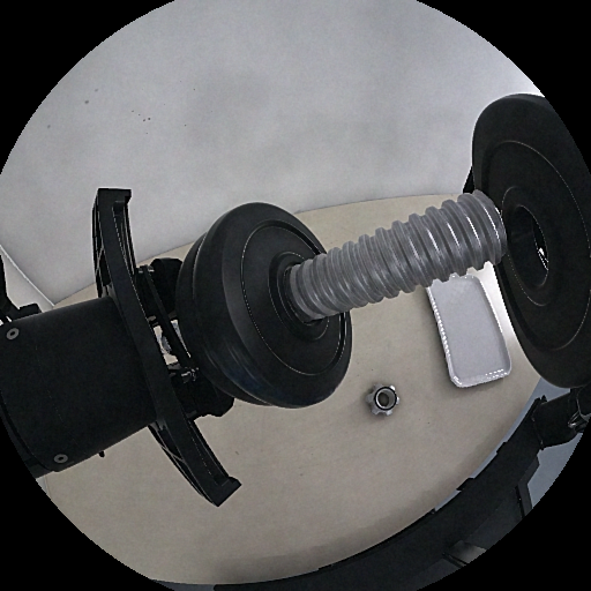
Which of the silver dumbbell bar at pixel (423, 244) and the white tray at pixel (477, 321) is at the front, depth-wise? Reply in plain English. Weighing the silver dumbbell bar at pixel (423, 244) against the white tray at pixel (477, 321) for camera distance, the nearer is the silver dumbbell bar.
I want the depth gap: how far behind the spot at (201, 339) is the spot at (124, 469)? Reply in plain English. From the viewpoint, the spot at (124, 469) is farther than the spot at (201, 339) by approximately 0.136m.
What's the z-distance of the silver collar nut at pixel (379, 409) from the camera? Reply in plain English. The silver collar nut at pixel (379, 409) lies at roughly 0.271m from the camera.
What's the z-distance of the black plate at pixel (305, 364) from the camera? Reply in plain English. From the viewpoint of this photo, the black plate at pixel (305, 364) is 0.081m away.
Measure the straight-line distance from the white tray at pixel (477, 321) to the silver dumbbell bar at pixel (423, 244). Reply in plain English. The direct distance between the white tray at pixel (477, 321) and the silver dumbbell bar at pixel (423, 244) works out to 0.477m.
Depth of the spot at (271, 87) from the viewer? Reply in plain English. Relative to the camera, the spot at (271, 87) sits at a depth of 0.279m.
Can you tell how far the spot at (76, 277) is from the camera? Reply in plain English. The distance between the lens and the spot at (76, 277) is 0.382m.
